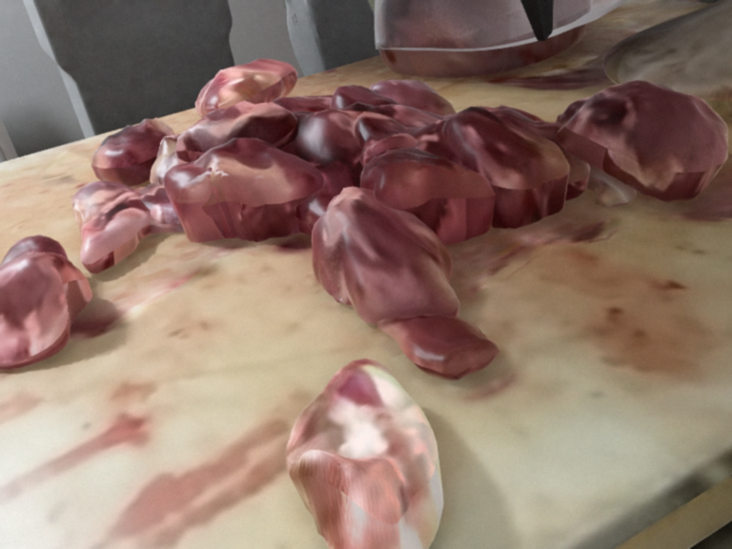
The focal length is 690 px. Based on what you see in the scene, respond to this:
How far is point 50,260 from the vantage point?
0.875 feet

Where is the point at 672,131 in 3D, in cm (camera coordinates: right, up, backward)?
(12.3, 5.7, -27.5)

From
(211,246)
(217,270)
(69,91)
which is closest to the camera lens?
(217,270)

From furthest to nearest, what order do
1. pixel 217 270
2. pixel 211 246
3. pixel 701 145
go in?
pixel 211 246
pixel 217 270
pixel 701 145

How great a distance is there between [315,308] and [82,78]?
1.752 ft

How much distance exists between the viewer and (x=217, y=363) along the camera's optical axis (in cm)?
24.2

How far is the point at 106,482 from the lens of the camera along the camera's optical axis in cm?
20.0

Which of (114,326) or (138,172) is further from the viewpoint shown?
(138,172)

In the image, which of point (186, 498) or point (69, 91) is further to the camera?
point (69, 91)

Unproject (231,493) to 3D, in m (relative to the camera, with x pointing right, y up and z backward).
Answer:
(-0.037, -0.060, -0.188)

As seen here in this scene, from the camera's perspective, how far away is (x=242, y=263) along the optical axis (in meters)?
0.305

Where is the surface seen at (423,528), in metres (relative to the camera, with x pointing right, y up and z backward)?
(0.013, -0.059, -0.160)

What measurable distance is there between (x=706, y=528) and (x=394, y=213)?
0.491 feet

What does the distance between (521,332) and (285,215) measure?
0.131 m

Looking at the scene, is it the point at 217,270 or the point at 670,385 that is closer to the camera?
the point at 670,385

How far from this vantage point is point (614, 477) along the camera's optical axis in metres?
0.173

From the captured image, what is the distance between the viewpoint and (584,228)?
0.284 metres

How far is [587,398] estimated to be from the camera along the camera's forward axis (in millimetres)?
198

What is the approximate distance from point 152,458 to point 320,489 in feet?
0.235

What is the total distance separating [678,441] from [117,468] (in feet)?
0.518

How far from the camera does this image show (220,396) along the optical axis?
0.226 m

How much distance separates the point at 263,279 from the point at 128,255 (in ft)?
0.274

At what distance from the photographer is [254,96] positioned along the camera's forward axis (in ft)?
1.520
